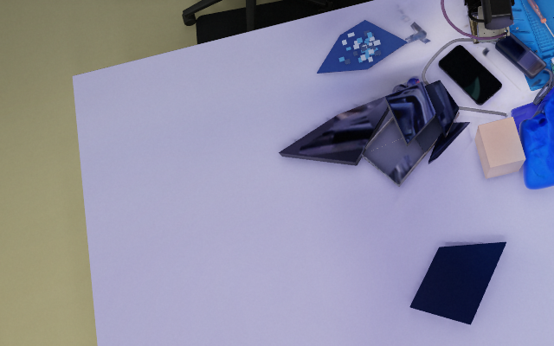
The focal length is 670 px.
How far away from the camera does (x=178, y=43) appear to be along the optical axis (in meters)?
2.65

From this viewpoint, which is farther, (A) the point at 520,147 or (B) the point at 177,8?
(B) the point at 177,8

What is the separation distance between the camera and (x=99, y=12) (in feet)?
9.06

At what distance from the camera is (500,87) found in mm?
1598

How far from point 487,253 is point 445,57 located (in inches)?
19.14

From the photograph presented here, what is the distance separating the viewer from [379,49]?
1685 millimetres

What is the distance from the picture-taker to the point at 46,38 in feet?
9.16

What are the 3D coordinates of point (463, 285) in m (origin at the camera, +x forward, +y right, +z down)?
(1.497, 0.416, 0.250)

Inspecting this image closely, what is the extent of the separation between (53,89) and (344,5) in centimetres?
121.6

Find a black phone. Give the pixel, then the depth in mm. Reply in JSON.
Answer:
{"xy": [477, 79], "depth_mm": 1615}

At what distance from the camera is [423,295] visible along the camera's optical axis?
1511 millimetres

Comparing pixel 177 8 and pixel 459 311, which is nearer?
pixel 459 311

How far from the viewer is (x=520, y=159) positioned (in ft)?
4.73

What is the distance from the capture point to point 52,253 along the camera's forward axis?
101.83 inches

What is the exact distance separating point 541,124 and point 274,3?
136.3 cm

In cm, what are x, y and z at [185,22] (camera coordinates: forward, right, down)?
(261.6, -35.5, -58.8)

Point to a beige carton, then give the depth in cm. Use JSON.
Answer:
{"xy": [501, 136], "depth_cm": 146.1}

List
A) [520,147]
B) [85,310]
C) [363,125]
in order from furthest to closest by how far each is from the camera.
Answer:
[85,310] > [363,125] > [520,147]

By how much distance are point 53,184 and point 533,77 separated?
1848 millimetres
